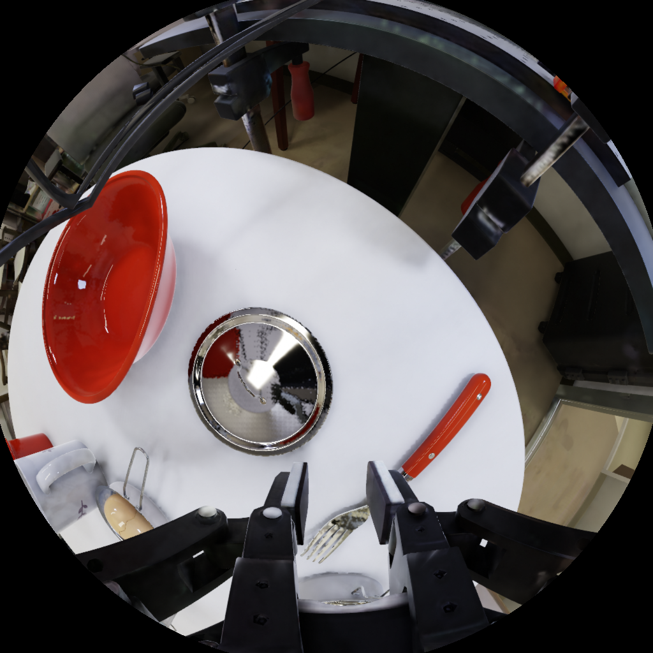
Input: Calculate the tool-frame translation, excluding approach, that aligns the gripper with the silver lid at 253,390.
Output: 51 mm to the left; 36 mm up
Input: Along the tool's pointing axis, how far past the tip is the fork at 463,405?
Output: 33 mm
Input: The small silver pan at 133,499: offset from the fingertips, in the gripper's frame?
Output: 175 mm to the left; 79 mm down; 28 mm forward
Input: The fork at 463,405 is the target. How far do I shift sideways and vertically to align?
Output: 85 mm to the right; 23 mm up
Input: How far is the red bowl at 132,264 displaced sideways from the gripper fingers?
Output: 167 mm to the left
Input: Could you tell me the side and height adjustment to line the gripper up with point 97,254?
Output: 210 mm to the left; 139 mm up
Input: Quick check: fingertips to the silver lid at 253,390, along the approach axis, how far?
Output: 41 mm
